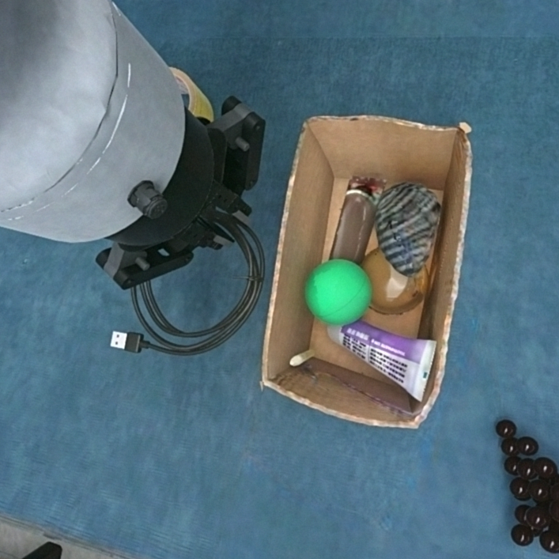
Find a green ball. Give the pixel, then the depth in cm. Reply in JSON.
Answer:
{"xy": [341, 285], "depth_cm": 43.3}

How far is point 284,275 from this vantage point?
398mm

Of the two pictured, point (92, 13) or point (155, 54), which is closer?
point (92, 13)

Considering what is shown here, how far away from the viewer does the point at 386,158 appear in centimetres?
44.6

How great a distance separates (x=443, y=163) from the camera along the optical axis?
0.43 meters

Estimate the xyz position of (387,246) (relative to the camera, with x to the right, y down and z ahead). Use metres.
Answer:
(0.107, -0.033, 0.458)

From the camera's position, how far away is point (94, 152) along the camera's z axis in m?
0.14

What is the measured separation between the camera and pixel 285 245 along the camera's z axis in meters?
0.39

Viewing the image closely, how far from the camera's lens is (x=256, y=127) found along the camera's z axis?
0.26 m

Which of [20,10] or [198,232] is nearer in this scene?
[20,10]

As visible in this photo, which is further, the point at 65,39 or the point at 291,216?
the point at 291,216

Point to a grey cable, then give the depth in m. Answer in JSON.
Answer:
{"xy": [224, 219], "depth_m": 0.350}

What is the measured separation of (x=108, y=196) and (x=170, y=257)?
0.461ft

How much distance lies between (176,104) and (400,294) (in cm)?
34.2

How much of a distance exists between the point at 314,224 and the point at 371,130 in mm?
117

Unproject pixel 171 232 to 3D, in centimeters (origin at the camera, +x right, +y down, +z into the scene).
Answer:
(-5.1, -2.2, 22.2)

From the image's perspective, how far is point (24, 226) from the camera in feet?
0.52

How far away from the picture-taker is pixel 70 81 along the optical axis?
0.403 ft

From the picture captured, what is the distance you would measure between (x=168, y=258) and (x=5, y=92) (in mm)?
187
